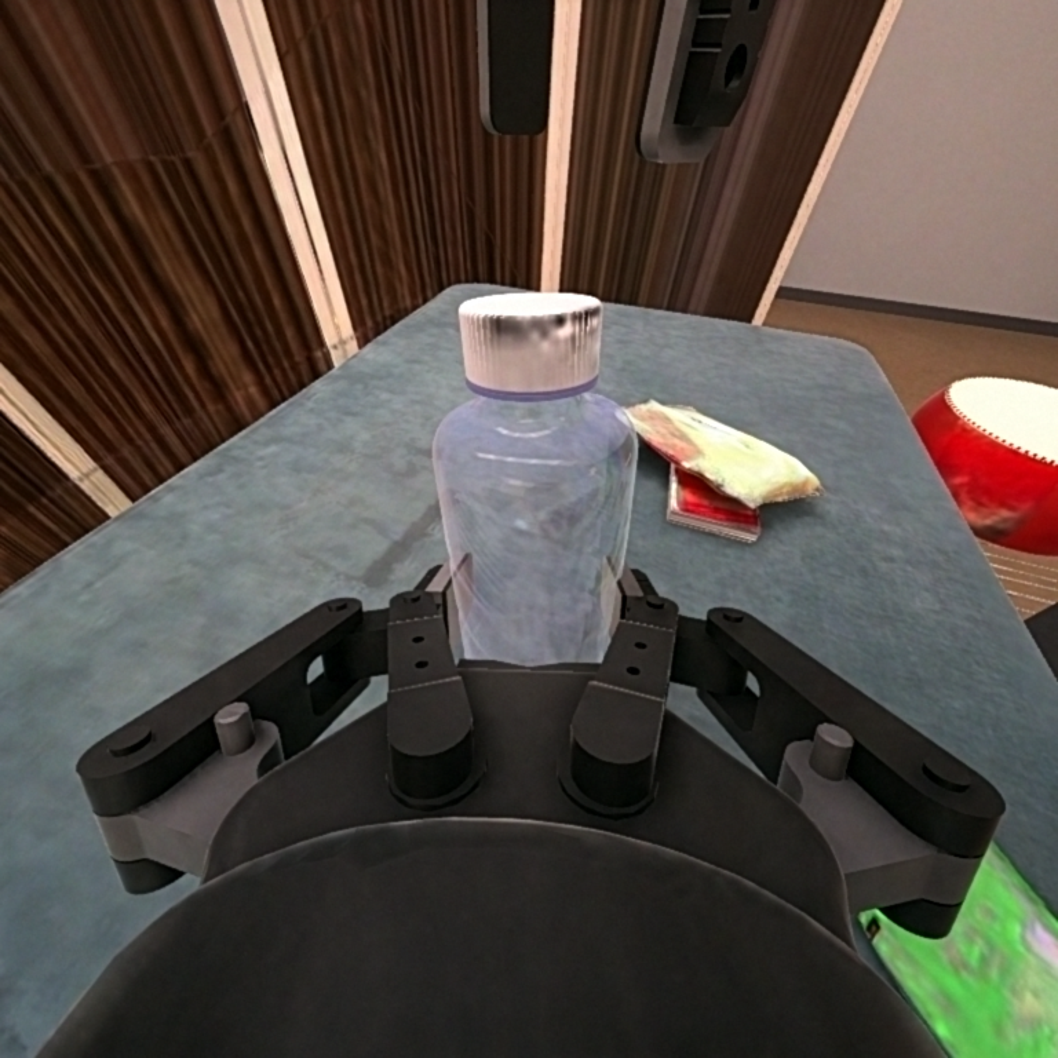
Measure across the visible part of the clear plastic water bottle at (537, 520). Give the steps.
True size ≈ 4.9 cm
Edge pixels: (442, 522), (629, 520)
Apparent size = sqrt((629 - 442)^2 + (522 - 520)^2) = 187 px
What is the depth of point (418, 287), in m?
0.786
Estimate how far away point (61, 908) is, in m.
0.179
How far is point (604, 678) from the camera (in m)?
0.072
